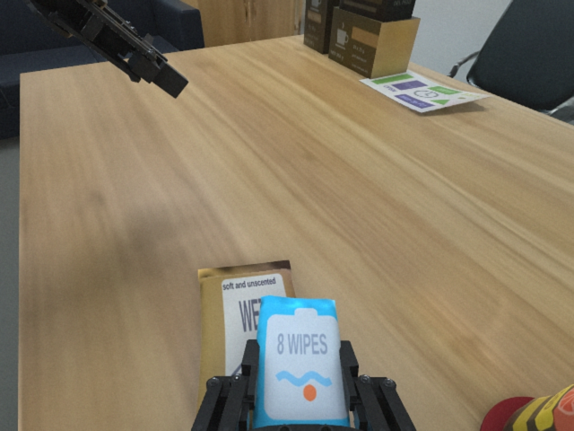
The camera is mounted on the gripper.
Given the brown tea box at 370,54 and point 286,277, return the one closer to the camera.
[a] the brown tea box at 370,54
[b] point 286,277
b
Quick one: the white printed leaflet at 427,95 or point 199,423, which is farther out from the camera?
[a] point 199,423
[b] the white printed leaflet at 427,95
b
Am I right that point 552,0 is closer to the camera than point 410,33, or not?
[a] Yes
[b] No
b
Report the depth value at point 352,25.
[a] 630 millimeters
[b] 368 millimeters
a
